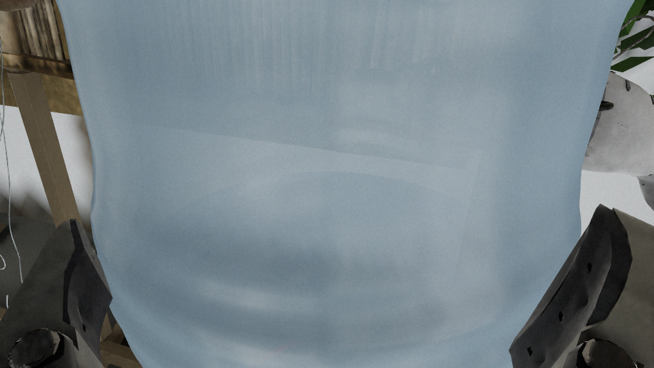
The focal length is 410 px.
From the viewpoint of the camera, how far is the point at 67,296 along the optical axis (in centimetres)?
9.1

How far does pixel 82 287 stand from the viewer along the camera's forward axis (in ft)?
0.327

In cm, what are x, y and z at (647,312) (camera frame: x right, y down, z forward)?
(5.4, 2.2, 6.8)

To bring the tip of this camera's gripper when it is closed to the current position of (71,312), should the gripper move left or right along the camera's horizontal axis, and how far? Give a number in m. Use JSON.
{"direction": "left", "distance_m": 0.055}

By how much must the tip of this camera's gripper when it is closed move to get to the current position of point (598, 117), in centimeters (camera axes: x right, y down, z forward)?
(29.3, -7.7, 31.1)

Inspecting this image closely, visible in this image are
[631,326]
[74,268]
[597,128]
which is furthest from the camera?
[597,128]

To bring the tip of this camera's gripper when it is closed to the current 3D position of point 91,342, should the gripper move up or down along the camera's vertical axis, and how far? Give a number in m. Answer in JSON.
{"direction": "down", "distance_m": 0.032}

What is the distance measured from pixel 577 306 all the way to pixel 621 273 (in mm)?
21

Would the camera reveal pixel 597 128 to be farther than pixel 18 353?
Yes

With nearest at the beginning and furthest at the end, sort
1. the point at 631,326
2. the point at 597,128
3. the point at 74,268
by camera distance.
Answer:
1. the point at 631,326
2. the point at 74,268
3. the point at 597,128

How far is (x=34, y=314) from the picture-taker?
0.286 ft

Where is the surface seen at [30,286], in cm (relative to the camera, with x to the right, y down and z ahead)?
(-6.7, 2.3, 9.3)

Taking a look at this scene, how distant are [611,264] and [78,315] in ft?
0.366

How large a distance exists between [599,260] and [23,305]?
0.121 meters

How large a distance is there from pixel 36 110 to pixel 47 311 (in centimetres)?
179.1

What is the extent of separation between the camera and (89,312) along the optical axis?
102 mm

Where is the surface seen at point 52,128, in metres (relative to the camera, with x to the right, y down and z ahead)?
(-1.074, -0.216, 1.599)

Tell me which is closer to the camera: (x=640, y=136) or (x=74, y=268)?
(x=74, y=268)

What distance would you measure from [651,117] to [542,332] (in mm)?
480

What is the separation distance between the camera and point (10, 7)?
1.201m

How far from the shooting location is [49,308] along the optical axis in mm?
88

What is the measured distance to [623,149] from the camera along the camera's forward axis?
0.449 metres

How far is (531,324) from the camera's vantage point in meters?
0.112

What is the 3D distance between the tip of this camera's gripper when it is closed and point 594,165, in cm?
44.7

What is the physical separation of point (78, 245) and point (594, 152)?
490 mm

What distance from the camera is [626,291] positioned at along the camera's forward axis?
70 mm
